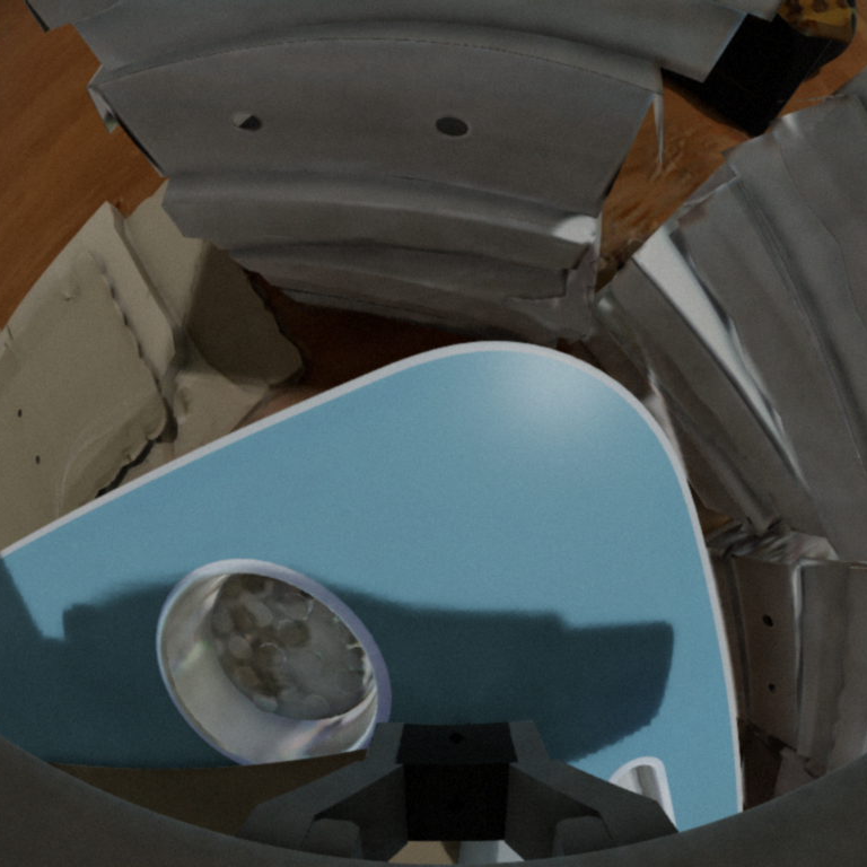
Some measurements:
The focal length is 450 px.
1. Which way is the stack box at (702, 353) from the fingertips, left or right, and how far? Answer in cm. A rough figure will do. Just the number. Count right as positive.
+12
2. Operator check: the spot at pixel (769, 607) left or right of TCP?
right
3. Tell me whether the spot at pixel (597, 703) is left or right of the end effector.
right
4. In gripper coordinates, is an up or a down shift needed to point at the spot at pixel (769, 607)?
down
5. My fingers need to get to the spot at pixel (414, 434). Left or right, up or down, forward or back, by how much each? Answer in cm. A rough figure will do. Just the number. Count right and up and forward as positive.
-1, +7, +4
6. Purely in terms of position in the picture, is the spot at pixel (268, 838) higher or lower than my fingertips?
lower
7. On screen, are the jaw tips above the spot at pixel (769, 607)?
no
